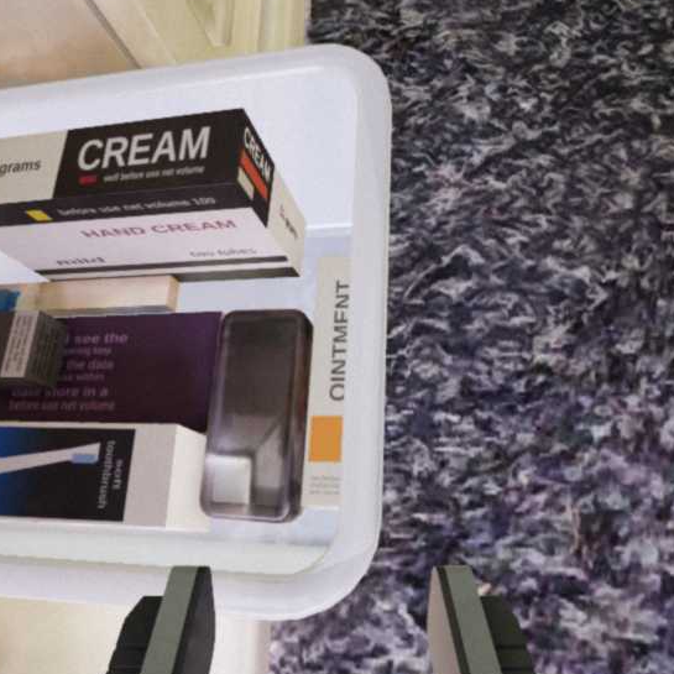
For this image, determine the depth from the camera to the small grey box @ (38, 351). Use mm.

About 329 millimeters.

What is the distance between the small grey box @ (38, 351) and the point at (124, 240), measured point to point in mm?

I get 77 millimeters.

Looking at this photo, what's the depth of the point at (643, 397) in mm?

That's 365 millimeters.

